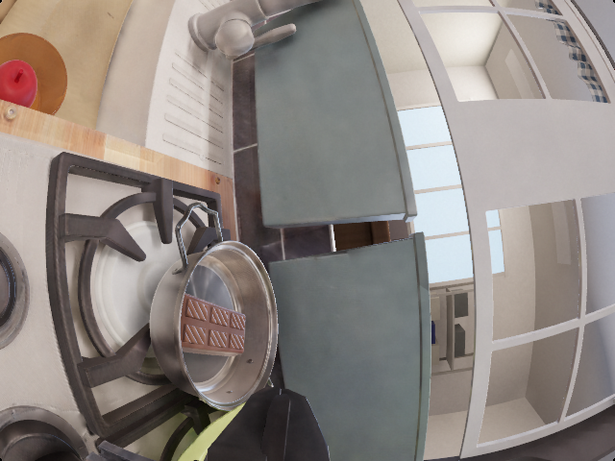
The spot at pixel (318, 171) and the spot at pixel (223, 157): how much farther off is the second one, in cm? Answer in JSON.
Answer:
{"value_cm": 5.6}
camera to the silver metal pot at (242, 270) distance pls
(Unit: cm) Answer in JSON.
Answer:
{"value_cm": 17.5}
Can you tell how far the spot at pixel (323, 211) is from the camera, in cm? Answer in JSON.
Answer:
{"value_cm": 19.0}
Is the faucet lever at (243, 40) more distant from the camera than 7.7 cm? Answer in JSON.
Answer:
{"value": true}
